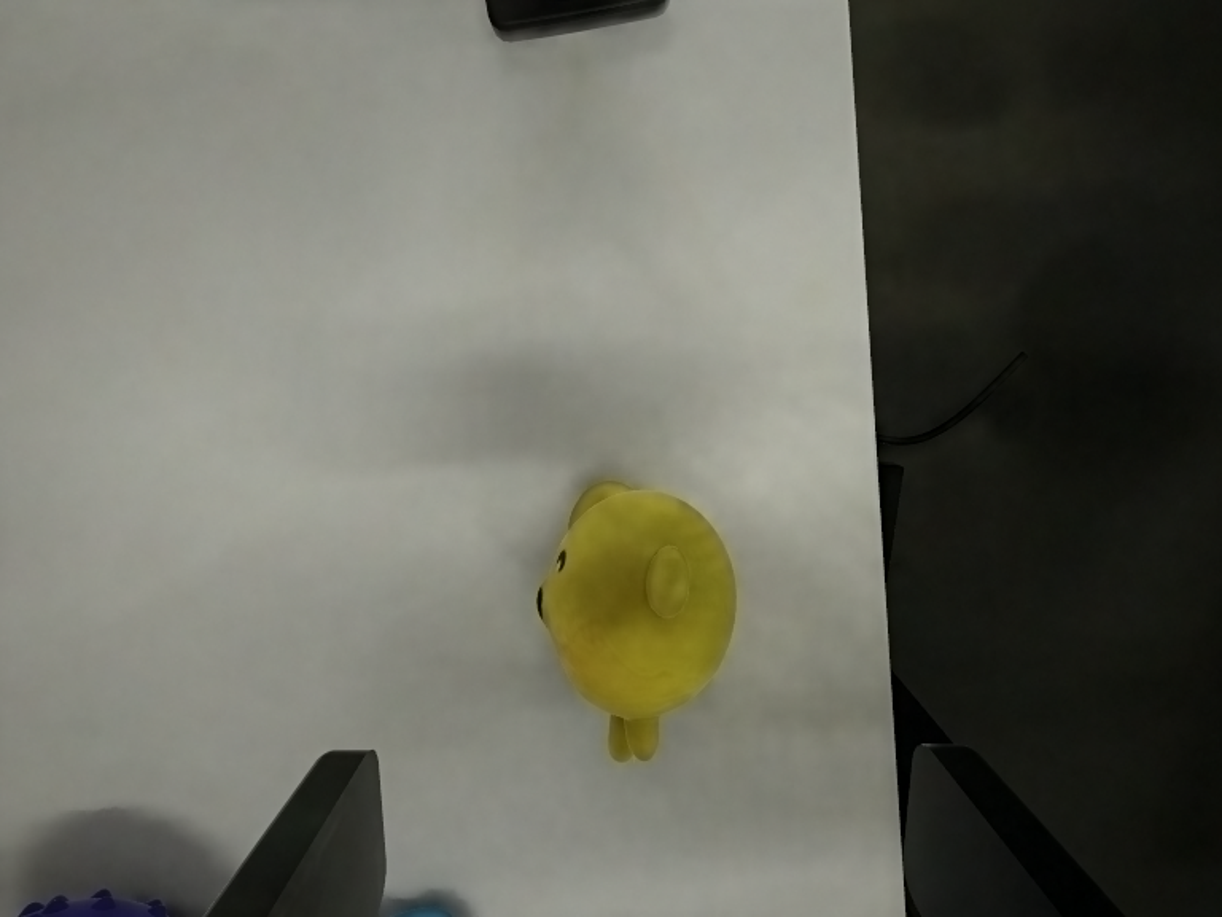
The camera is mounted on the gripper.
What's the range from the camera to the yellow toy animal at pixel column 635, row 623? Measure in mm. The depth is 111 millimetres.
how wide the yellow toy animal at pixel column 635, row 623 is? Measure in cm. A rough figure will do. roughly 4 centimetres
